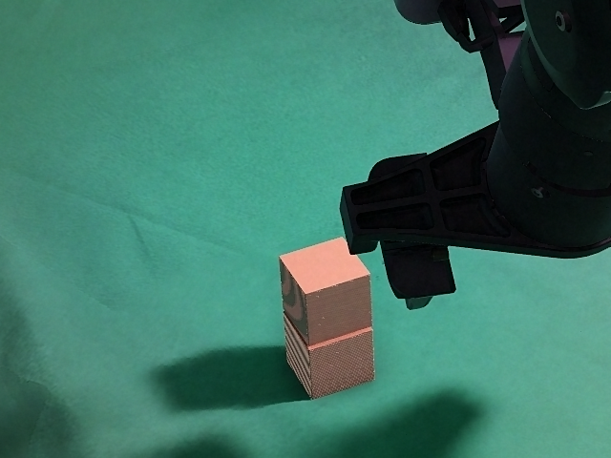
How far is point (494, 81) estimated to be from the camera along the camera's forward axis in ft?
2.115

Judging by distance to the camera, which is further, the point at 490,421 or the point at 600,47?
the point at 490,421

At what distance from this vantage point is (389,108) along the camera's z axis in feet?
3.218

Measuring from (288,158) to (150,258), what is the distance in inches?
4.10

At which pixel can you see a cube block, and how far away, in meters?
(320, 300), 0.769 meters

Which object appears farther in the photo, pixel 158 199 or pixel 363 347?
pixel 158 199

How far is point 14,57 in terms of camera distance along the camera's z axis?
1045mm

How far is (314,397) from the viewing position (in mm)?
797

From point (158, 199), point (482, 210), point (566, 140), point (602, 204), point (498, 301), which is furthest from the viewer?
point (158, 199)

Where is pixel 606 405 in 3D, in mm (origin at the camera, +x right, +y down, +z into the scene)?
(131, 77, 784)

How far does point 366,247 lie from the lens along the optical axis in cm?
66.1

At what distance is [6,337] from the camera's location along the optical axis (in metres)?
0.844

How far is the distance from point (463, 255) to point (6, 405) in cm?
23.0

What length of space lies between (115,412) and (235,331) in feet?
0.241

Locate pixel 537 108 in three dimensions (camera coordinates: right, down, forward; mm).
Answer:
(74, -38, 576)

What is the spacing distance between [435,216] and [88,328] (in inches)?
9.82

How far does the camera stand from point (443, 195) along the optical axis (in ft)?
2.152

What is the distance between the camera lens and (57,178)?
0.945 m
